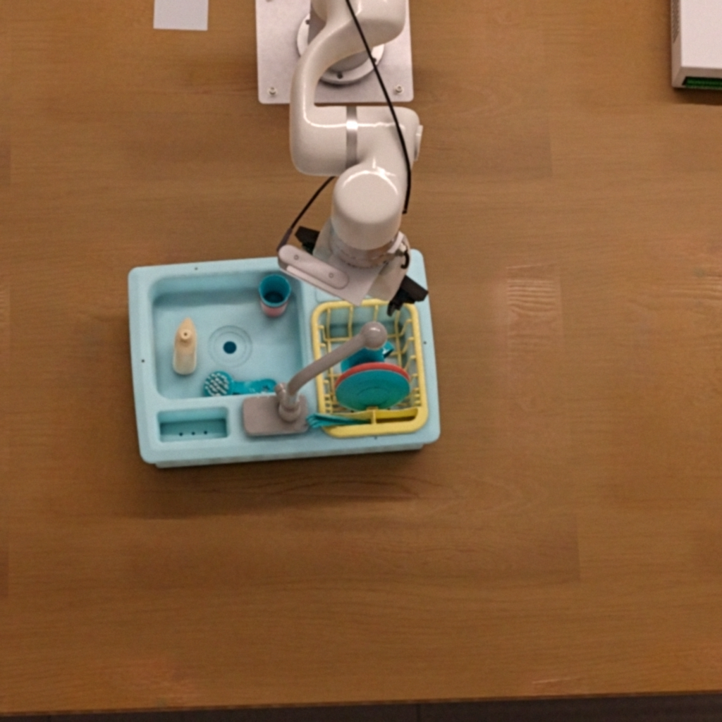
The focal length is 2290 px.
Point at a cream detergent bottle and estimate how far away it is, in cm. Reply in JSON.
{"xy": [184, 352], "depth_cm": 300.6}
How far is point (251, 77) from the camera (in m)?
3.255
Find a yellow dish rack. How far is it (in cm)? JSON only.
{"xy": [395, 419], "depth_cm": 304.4}
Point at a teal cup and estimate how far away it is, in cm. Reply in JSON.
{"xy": [280, 287], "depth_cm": 308.1}
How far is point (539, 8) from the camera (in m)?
3.313
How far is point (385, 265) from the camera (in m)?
2.616
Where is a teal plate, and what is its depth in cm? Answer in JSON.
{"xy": [383, 387], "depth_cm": 299.4}
